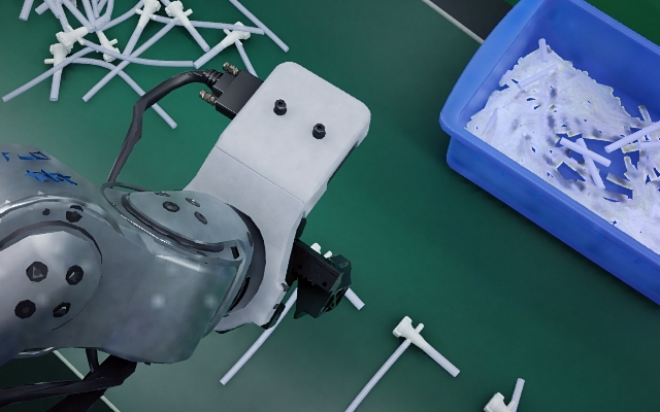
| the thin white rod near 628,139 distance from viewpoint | 584 millimetres |
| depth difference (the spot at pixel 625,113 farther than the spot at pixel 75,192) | 336 millimetres |
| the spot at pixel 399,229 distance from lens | 571 millimetres |
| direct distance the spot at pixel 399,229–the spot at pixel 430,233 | 20 millimetres |
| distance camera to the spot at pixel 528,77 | 598 millimetres |
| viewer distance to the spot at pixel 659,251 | 555 millimetres |
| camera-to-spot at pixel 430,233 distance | 571 millimetres |
